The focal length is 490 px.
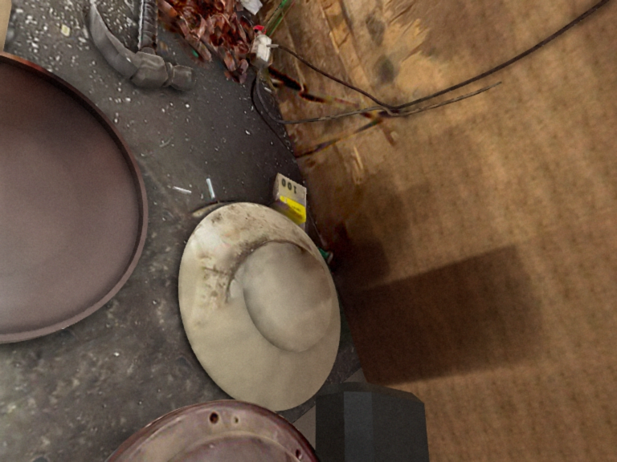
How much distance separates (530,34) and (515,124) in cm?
7.5

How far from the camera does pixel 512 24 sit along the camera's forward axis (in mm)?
425

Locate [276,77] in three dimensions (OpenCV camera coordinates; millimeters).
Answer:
(-39, -188, 601)

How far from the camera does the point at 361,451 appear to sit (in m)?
0.217

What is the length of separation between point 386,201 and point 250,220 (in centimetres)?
14.5

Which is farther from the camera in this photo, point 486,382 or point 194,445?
point 486,382

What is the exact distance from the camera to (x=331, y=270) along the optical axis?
1.865 feet

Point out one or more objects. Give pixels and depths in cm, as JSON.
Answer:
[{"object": "cream round disc", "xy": [268, 301], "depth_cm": 42.1}, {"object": "white electrical plug", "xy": [259, 55], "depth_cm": 57.1}, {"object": "small yellow box", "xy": [291, 201], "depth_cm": 53.1}]

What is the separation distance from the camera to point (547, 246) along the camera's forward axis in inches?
16.54

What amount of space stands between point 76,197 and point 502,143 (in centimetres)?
35.6

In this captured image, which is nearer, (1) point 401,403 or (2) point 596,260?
(1) point 401,403

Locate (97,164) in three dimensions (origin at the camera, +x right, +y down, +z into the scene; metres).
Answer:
(-0.163, -0.051, 0.380)

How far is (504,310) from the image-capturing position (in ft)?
1.466

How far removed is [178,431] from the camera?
0.283 metres

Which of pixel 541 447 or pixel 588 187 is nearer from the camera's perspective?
pixel 588 187

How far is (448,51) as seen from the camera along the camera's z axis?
0.463m

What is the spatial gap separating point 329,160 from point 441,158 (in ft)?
0.440

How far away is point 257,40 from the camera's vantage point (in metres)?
0.582
